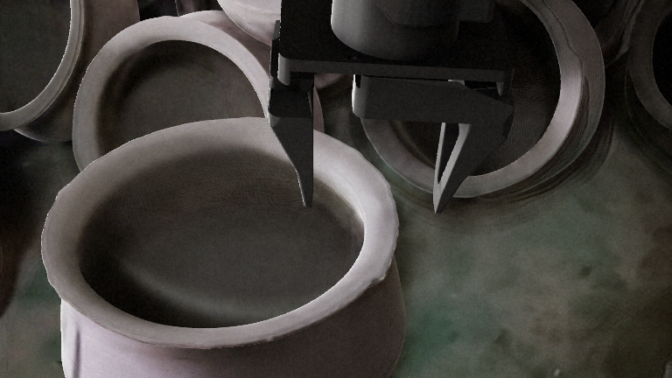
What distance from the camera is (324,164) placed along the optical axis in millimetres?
595

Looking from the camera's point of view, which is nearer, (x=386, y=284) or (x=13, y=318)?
(x=386, y=284)

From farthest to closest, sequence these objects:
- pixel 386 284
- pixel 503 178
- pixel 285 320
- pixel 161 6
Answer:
1. pixel 161 6
2. pixel 503 178
3. pixel 386 284
4. pixel 285 320

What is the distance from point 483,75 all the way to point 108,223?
0.787 ft

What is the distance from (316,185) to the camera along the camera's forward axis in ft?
2.008

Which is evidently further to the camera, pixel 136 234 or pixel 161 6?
pixel 161 6

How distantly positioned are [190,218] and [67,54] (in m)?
0.260

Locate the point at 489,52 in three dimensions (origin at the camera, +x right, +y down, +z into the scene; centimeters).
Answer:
(6.7, -6.0, 47.7)

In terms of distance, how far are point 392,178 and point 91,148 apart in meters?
0.250

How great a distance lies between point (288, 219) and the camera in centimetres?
65.6

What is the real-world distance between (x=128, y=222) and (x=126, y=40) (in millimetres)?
232

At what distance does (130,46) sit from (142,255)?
0.228 meters

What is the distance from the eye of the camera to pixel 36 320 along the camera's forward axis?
0.850m

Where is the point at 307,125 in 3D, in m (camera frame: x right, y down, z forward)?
(-0.013, -0.028, 0.480)

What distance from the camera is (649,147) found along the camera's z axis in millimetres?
930

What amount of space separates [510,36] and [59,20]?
1.320 ft

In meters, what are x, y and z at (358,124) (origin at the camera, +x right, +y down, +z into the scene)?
(0.020, -0.056, 0.954)

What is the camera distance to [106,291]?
2.019 ft

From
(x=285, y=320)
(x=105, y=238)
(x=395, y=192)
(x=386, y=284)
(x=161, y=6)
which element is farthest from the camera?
(x=161, y=6)

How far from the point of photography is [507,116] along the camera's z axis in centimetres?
48.0

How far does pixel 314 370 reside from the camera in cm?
51.6

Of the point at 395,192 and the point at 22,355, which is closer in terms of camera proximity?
the point at 22,355

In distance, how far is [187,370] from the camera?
50.6 centimetres
